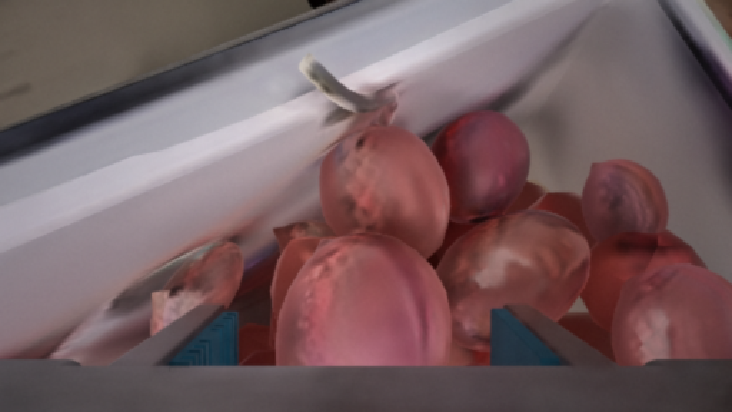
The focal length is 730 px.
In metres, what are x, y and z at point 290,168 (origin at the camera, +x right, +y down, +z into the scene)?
(-0.018, -0.009, 0.181)

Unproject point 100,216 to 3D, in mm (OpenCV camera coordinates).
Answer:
(-55, 2, 151)

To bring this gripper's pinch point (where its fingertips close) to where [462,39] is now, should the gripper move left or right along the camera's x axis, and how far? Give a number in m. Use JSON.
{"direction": "right", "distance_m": 0.023}

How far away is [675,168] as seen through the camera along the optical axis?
20.4cm

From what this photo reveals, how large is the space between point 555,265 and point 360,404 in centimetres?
14.1

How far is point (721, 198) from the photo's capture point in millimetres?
191

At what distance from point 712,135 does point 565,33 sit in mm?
46

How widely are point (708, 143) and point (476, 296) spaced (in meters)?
0.070

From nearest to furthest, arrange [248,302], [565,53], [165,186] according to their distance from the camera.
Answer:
1. [165,186]
2. [565,53]
3. [248,302]

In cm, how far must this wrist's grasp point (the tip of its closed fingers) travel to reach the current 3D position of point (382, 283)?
1.8

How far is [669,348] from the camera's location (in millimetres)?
172

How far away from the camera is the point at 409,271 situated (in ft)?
0.531

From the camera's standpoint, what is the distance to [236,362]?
0.519 ft

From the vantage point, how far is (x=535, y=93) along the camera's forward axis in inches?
9.20

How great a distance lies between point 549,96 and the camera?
244 millimetres

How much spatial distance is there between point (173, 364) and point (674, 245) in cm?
13.5

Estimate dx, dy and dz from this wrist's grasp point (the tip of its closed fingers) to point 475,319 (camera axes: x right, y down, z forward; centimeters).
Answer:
(2.8, -0.4, 2.7)

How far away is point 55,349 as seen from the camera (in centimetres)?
21.4

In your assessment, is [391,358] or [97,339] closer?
[391,358]

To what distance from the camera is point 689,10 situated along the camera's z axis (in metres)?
0.179

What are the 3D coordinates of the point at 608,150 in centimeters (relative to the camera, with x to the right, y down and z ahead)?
(7.7, -1.7, 23.2)

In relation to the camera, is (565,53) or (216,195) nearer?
(216,195)

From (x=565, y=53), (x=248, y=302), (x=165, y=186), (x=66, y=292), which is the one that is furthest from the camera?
(x=248, y=302)

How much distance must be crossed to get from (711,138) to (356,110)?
0.302 ft

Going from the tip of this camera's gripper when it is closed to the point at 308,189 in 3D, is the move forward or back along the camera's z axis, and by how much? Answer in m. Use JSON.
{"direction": "forward", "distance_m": 0.040}

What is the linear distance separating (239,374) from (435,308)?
10.3 cm

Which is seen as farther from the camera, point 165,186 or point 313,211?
point 313,211
